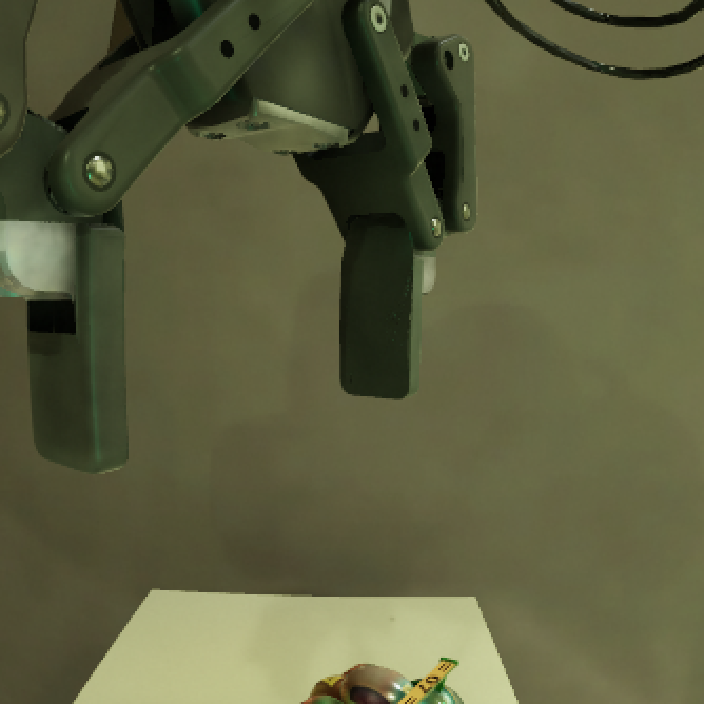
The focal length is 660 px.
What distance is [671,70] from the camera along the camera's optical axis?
0.812 ft

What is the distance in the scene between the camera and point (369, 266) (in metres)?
0.173

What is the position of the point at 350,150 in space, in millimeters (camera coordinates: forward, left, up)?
(159, 1, 50)

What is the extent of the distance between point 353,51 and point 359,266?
5.9cm

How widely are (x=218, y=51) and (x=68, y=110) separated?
26 mm

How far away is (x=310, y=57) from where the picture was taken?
0.126 meters

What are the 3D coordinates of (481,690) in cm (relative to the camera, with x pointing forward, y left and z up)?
(34.8, -7.3, -19.8)

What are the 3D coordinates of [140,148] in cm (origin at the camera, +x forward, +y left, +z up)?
(9.4, 3.2, 3.1)

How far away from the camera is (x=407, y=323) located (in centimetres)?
16.7

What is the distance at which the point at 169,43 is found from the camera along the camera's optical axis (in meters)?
0.097

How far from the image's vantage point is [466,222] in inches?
7.25

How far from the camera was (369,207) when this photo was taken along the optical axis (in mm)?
167

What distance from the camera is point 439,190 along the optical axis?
0.638 feet

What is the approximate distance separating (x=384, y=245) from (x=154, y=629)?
1.194ft

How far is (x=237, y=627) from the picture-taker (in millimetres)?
432
